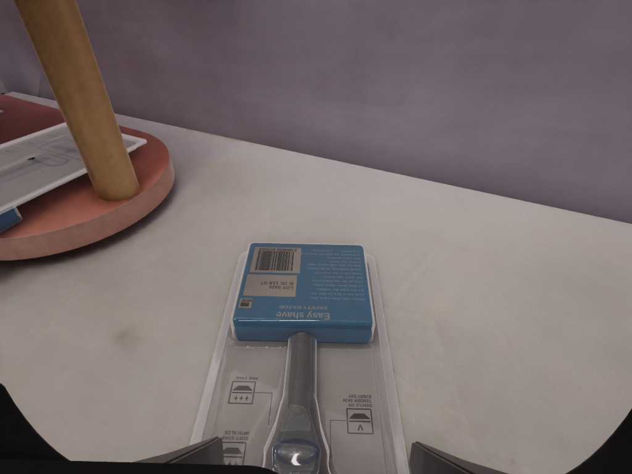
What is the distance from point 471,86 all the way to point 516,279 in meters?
0.167

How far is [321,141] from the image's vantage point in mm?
399

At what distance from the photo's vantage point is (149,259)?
26.7 centimetres

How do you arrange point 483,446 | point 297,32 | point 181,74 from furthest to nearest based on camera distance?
point 181,74 → point 297,32 → point 483,446

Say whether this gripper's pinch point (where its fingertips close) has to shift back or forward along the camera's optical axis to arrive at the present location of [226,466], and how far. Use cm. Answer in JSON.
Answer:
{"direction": "back", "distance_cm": 10.7}

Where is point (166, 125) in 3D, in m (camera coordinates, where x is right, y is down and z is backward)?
(-0.189, -0.141, -0.456)

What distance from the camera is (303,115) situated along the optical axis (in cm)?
38.8

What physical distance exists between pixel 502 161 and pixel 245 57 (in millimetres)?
276

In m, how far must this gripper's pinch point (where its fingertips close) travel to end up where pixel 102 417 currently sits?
0.113

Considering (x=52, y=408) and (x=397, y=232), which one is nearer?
(x=52, y=408)

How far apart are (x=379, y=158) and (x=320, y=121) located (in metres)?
0.075

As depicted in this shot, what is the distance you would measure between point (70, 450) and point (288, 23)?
1.165 ft

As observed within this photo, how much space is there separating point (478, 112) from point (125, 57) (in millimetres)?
410

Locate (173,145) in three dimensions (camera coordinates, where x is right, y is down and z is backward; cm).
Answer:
(-16.3, -10.4, -41.2)

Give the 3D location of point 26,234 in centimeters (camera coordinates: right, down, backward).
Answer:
(-19.5, -0.1, -24.2)

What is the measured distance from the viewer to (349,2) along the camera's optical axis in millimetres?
306

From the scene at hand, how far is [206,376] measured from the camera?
0.648 feet

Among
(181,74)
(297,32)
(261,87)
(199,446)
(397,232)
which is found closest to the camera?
(199,446)

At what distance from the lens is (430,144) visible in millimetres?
351

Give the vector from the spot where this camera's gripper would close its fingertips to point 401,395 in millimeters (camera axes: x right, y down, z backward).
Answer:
(45, 0, -48)

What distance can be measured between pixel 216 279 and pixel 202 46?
0.906 ft

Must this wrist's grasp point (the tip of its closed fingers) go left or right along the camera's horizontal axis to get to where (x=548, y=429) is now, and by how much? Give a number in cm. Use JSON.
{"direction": "right", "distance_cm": 11.6}

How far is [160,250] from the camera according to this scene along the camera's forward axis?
27.6cm

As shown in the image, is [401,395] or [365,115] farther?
[365,115]

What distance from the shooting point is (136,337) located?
0.708ft

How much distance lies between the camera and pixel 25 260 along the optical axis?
0.868 feet

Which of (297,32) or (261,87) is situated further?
(261,87)
